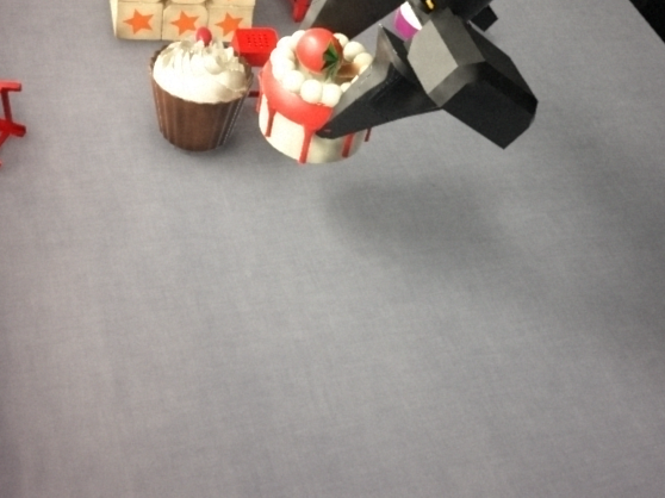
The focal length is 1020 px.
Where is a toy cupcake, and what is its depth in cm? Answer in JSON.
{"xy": [196, 98], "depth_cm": 56.2}
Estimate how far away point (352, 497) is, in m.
0.462
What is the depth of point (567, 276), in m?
0.598
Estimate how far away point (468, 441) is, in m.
0.499
